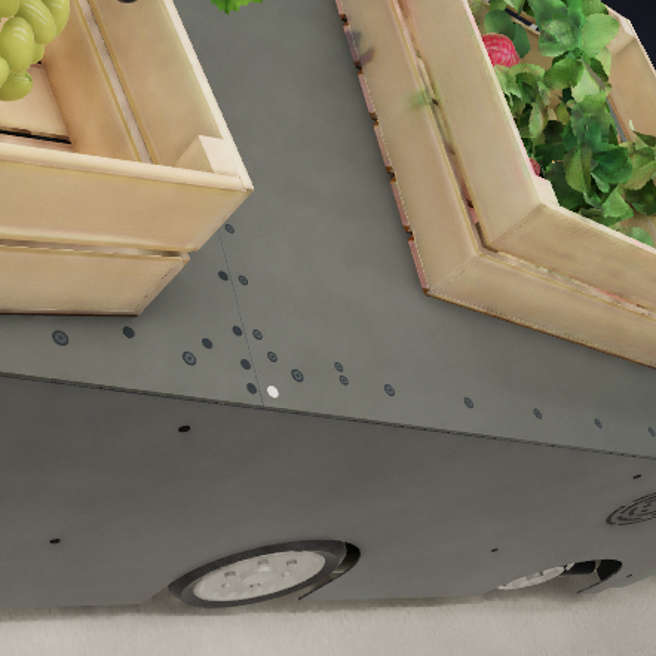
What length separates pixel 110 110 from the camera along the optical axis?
0.68 metres

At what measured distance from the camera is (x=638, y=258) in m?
0.95

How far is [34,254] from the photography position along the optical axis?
557 millimetres

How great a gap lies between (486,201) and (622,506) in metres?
0.48

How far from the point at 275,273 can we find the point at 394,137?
0.27m

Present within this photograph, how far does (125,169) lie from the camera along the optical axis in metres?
0.53

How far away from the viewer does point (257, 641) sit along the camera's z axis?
3.886ft

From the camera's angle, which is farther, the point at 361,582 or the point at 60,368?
the point at 361,582

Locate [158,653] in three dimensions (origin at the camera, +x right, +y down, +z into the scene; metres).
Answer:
(-0.191, 0.366, 1.086)

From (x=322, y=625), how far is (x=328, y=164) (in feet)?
2.06

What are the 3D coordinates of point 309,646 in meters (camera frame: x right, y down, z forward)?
(-0.023, 0.403, 1.233)

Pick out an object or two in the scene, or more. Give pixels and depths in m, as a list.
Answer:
- leafy red produce [612, 172]: 0.872 m

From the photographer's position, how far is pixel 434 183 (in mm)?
949

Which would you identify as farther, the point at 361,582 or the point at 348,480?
the point at 361,582

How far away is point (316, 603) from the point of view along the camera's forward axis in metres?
1.28

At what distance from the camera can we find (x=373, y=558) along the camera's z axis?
111.7 centimetres

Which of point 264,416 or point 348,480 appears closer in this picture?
point 264,416

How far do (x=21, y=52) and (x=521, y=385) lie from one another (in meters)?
0.57
